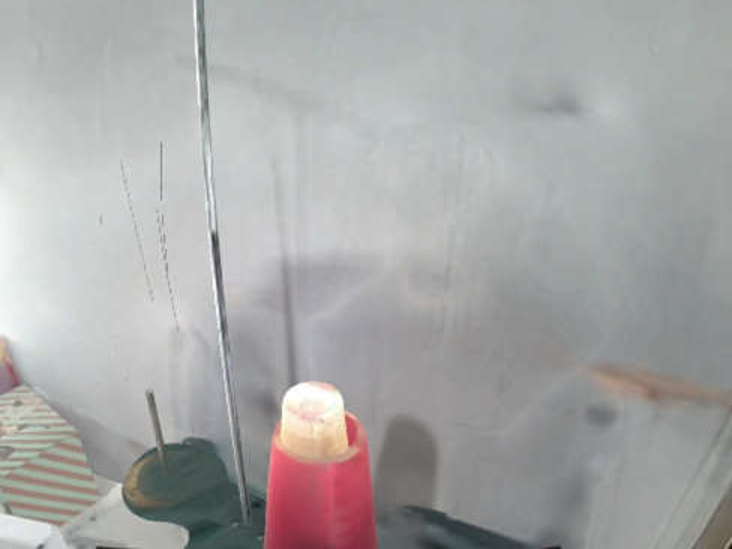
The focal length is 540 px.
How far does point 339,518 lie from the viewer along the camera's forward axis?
0.257 meters

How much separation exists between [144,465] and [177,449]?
0.036 metres

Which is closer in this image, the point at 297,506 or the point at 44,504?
the point at 297,506

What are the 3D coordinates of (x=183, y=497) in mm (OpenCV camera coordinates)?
(-149, 182, 398)

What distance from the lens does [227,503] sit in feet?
1.302

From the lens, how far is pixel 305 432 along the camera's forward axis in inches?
9.61

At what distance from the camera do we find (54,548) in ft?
1.140

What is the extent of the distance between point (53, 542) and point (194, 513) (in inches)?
4.94

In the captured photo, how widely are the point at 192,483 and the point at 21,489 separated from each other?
0.185 m

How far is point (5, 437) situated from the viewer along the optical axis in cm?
43.5

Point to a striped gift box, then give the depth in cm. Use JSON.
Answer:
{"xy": [21, 444], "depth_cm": 42.9}

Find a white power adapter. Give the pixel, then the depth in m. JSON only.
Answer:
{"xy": [20, 546], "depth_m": 0.329}

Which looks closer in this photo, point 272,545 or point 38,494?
point 272,545

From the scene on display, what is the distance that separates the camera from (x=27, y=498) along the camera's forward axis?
418mm

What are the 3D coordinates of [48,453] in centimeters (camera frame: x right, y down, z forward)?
(-30.5, 16.9, 43.5)

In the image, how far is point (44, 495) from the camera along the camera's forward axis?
0.435 m

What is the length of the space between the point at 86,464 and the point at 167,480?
13.6cm

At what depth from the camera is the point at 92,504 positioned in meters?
0.491
